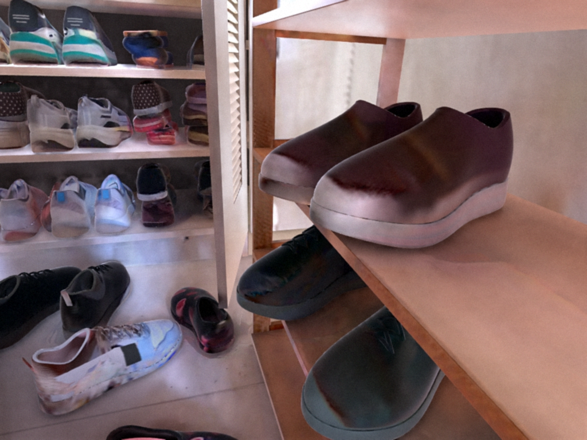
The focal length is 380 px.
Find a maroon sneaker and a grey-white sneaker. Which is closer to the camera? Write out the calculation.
Maroon sneaker: at (471, 177), depth: about 32.7 cm
Grey-white sneaker: at (49, 129), depth: about 85.4 cm
Compare the depths: 32.7 < 85.4
Answer: maroon sneaker
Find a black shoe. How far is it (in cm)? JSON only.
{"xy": [81, 311], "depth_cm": 73.2}
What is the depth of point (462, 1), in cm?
23.8
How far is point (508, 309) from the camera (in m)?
0.23
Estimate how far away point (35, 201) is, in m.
1.00
